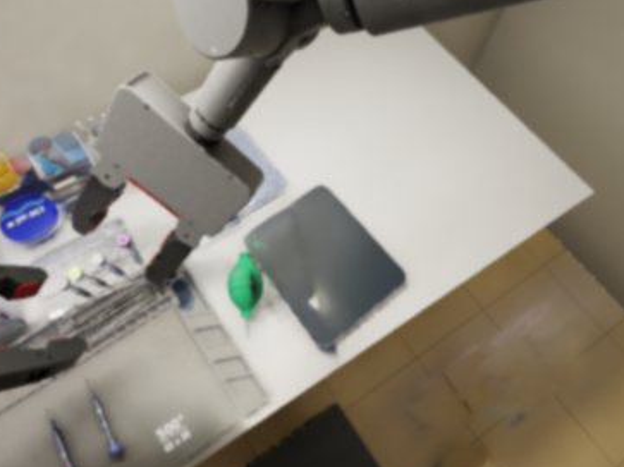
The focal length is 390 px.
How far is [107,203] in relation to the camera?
20.86 inches

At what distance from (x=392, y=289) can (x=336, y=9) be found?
472 mm

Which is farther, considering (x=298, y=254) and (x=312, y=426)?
(x=312, y=426)

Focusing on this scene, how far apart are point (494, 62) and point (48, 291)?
1618mm

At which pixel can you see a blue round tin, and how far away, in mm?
[36, 212], 672 mm

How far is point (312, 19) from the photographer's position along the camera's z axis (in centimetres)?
28.7

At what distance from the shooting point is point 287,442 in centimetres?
92.1

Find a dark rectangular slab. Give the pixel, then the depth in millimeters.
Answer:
(353,277), 657 millimeters

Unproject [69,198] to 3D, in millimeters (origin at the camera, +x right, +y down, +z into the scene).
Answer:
(-450, -56, 710)

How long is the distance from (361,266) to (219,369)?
292 mm

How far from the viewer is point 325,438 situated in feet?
3.046

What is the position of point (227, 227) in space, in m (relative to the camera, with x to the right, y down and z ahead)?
(-0.156, -0.002, 0.699)

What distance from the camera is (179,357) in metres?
0.595

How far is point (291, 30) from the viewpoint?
29.7cm

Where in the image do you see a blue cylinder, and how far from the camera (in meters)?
(40, 146), 0.663 meters

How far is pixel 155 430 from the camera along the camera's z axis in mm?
547

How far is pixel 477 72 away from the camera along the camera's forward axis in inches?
64.09

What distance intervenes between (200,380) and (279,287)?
19.4 centimetres

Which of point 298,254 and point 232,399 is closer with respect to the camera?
point 232,399
